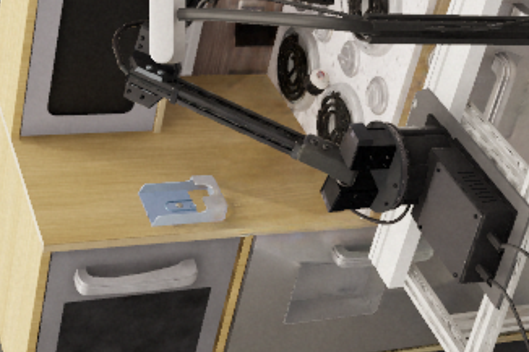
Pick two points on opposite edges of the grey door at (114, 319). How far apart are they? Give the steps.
Physical size ≈ 25.7 cm
Edges: (39, 326), (222, 311)
Size in pixels = √((222 - 39)² + (326 - 311)²) = 184 px
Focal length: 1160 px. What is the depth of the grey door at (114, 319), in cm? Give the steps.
Distance from the camera = focal length × physical size / size in pixels = 1160 × 25.7 / 184 = 162.0 cm
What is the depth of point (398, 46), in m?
1.55
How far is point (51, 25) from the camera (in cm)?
155.0
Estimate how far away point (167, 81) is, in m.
1.25
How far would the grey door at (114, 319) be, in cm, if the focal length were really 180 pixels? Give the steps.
Distance from the camera = focal length × physical size / size in pixels = 180 × 25.7 / 184 = 25.1 cm
